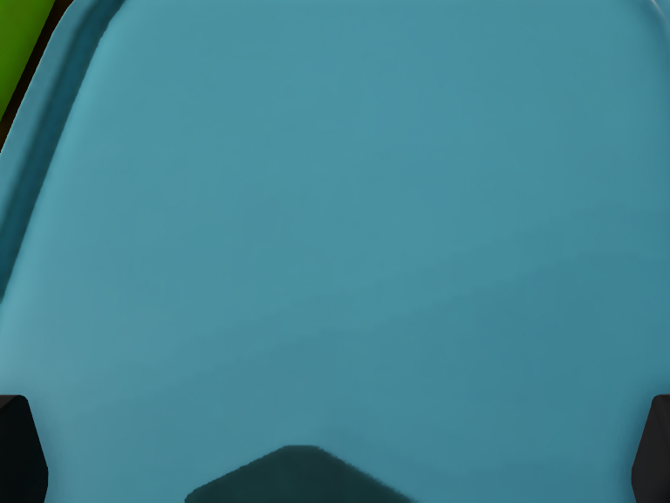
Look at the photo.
Operator: Point (88, 201) is how far from the camera? Tell me briefly.
Robot: I'd estimate 11.6 cm.
Operator: At what distance from the camera does point (119, 94) appear? Tell me briefly.
Robot: 12.4 cm or so.
Operator: How far into the scene is point (201, 219), counting from the camera? Tell me briefly.
Robot: I'd say 11.2 cm.
Operator: Compute the depth of point (43, 397) in camera coordinates. Tell me briefly.
Robot: The camera is 10.4 cm from point (43, 397).
Operator: Find the distance between point (135, 417) and the camera. Tell me briefly.
Robot: Roughly 10.1 cm from the viewpoint.
Operator: Would you say point (532, 22) lies more than 30 cm from where the camera is?
Robot: no
Operator: From the camera, how far is point (55, 203)? Tell me briefly.
Robot: Its depth is about 11.7 cm.
